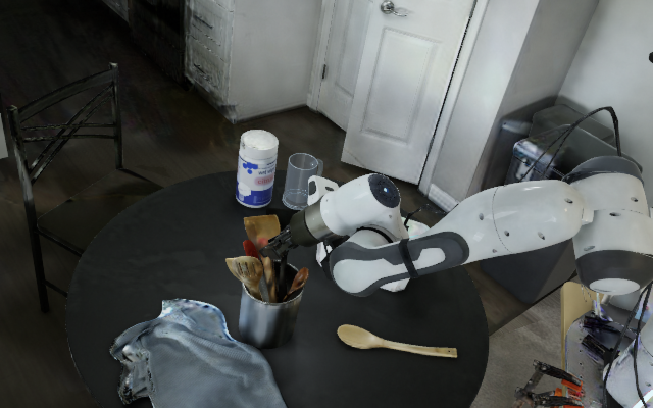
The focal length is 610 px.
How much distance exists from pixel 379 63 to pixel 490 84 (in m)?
0.57

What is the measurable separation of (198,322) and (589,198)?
91.2 centimetres

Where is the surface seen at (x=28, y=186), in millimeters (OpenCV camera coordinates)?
(-959, -57, 1969)

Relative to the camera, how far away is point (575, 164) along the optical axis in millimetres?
2452

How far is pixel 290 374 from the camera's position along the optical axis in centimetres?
137.7

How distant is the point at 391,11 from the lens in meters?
2.83

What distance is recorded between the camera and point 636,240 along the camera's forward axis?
88.7 cm

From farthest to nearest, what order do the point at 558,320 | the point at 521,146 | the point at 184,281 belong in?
the point at 558,320
the point at 521,146
the point at 184,281

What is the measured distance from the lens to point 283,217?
139.7 centimetres

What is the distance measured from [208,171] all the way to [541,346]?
1818mm

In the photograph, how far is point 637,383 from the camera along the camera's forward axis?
46.78 inches

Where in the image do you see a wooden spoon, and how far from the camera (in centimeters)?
(354, 337), 148.6 centimeters

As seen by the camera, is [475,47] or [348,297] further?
[475,47]

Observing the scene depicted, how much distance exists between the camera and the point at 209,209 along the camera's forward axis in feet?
5.86

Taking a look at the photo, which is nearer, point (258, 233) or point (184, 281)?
point (258, 233)

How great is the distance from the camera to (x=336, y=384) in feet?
4.52

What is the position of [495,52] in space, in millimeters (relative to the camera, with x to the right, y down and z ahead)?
(760, -682, 2758)

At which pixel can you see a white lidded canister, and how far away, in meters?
(256,191), 1.783 meters

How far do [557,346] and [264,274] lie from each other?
1.69 m

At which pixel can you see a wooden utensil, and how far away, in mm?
[251, 282], 1299 mm

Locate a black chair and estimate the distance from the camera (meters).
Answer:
(58, 224), 2.059 meters
